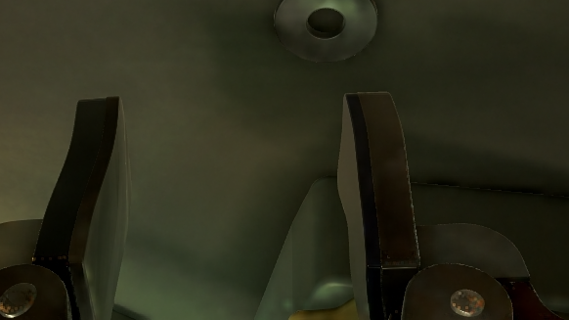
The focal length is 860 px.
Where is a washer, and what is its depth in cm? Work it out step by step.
Pixel: (345, 44)
Opposite edges: (273, 19), (378, 19)
Size in the image = 378 - 273 = 105 px
Real size ≈ 1.9 cm
Distance from the camera = focal length * real size / size in the image = 860 * 1.9 / 105 = 15.6 cm
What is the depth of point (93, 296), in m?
0.110
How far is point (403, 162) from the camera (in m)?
0.120
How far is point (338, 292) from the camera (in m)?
0.170
